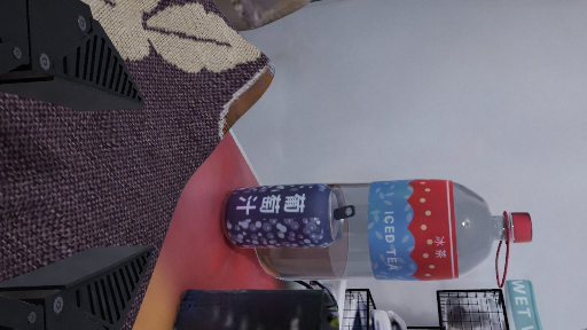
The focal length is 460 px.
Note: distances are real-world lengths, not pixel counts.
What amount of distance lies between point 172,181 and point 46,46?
9.70 inches

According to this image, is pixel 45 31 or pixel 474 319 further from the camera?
pixel 474 319

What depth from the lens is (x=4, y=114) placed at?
0.790ft

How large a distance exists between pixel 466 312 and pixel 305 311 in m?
0.418

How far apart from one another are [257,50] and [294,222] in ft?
0.547

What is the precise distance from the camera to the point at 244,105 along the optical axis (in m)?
0.425

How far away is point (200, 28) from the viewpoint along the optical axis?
0.394m

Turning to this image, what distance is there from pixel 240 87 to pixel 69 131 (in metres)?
0.171

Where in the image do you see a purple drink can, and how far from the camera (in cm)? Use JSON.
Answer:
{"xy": [302, 214], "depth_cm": 43.6}

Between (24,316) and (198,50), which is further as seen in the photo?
(198,50)

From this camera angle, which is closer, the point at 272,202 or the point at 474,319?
the point at 272,202

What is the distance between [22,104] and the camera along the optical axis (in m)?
0.252

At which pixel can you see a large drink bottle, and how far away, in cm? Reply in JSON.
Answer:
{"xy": [452, 224], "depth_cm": 45.6}

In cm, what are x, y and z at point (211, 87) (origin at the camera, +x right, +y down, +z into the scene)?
(-7.2, -6.8, 40.8)

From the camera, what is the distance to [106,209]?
0.302m

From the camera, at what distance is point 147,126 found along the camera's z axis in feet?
1.144

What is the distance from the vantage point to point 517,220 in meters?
0.473

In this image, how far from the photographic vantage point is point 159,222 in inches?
13.88

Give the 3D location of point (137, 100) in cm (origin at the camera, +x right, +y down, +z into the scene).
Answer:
(-6.5, -2.7, 19.3)
